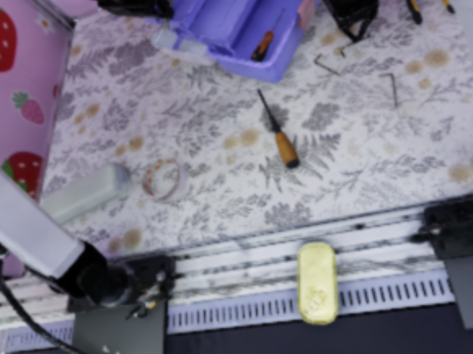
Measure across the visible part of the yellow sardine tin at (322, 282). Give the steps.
Real size ≈ 5.7 cm
Edges: (297, 284), (337, 282)
Apparent size = √((337 − 297)² + (284 − 282)²) = 40 px
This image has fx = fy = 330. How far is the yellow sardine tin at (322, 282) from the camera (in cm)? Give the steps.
Depth = focal length × real size ÷ apparent size = 330 × 5.7 ÷ 40 = 47.0 cm
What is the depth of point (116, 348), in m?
0.54
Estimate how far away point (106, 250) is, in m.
0.64
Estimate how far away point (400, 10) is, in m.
0.64
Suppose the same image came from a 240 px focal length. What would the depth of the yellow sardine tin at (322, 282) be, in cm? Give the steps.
Depth = focal length × real size ÷ apparent size = 240 × 5.7 ÷ 40 = 34.2 cm
